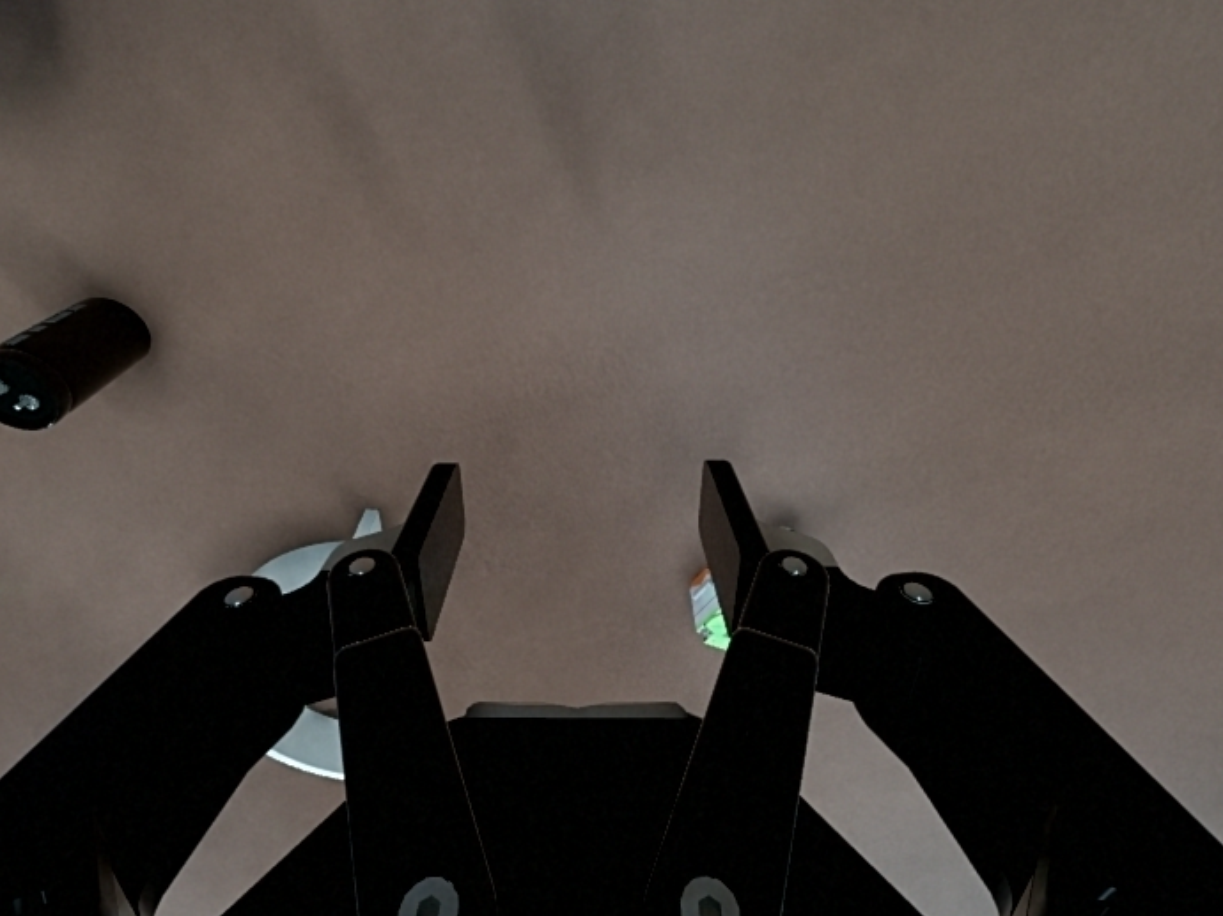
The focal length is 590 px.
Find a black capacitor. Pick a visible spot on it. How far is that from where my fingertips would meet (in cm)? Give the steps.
Where the fingertips would meet: at (581, 483), depth: about 15.3 cm
Black capacitor: at (4, 378), depth: about 17.8 cm
Ahead = object depth - fingertip depth = 17.8 - 15.3 = 2.5 cm
Right of the fingertips: about -17.5 cm
Down from the fingertips: about -2.7 cm
Total distance = sqrt(ahead^2 + right^2 + down^2) = sqrt(2.5^2 + (-17.5)^2 + (-2.7)^2) = 17.9 cm
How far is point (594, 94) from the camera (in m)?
0.183
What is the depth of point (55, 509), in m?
0.262
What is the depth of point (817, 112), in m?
0.187
